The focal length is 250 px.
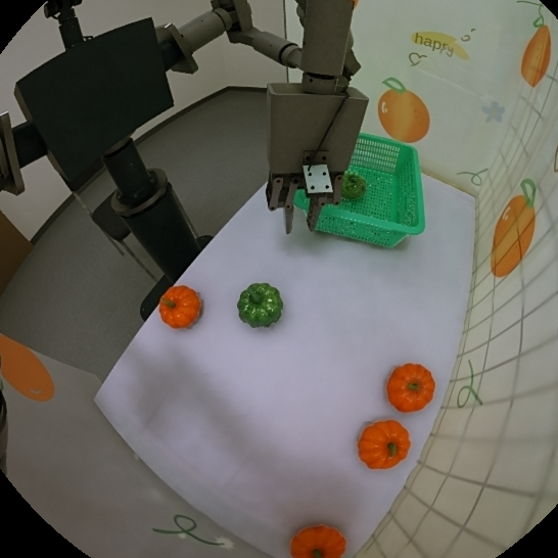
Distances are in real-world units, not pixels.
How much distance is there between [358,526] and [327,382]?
0.279 meters

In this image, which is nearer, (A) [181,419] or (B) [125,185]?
(A) [181,419]

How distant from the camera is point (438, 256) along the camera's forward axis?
483mm

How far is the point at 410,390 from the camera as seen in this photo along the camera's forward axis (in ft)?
1.041

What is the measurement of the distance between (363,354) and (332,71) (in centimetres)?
41.0

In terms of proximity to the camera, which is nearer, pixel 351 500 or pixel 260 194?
pixel 351 500

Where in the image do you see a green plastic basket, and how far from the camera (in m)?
(402, 186), 0.548 m

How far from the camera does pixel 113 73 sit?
25.5cm

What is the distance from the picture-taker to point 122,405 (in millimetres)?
377

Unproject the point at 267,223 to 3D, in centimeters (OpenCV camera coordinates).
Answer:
(-2.8, -12.9, 56.5)

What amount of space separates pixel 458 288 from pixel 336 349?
30.5 centimetres

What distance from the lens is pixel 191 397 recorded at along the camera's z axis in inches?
15.22

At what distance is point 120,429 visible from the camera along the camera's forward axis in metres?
0.352

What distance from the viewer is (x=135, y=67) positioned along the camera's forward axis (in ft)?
0.921

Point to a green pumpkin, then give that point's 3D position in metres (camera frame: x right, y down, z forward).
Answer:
(260, 313), at (-0.031, 0.057, 0.406)

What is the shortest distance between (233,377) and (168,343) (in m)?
0.147

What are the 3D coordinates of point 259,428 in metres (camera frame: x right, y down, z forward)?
(-0.035, 0.246, 0.355)

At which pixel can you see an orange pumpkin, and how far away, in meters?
[406, 394], 0.314 meters

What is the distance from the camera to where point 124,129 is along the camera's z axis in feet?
1.134
